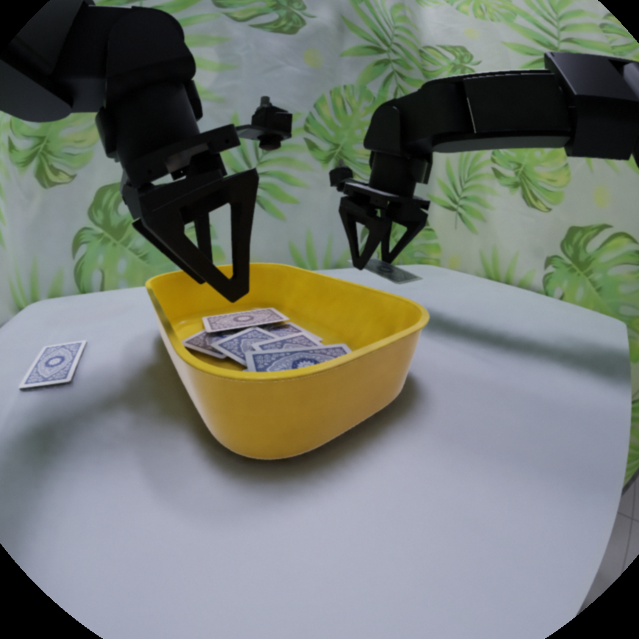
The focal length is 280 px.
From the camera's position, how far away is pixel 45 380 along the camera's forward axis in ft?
0.487

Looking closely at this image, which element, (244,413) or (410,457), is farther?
(410,457)

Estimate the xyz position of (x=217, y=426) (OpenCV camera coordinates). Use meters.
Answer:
(-0.049, 0.052, 0.122)

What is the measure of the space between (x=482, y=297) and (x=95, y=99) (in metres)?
0.589

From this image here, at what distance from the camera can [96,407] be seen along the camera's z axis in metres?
0.145

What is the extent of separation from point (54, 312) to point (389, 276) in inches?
19.34

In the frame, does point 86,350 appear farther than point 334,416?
Yes

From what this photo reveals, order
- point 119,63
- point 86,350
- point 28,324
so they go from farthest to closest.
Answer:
point 28,324 → point 86,350 → point 119,63

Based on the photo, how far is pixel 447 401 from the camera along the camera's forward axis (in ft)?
0.592

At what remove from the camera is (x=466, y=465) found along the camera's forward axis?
0.406 ft

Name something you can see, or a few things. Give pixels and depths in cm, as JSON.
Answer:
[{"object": "blue backed playing card", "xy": [55, 358], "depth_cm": 17.9}]

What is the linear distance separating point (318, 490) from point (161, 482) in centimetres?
7.7

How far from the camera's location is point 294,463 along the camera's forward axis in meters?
0.131

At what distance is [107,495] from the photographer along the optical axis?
8.9 cm

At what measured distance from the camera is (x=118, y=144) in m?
0.111

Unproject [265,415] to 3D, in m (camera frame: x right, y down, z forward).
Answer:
(-0.022, 0.040, 0.110)

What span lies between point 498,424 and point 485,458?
0.037 meters

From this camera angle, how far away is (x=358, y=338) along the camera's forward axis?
9.59 inches
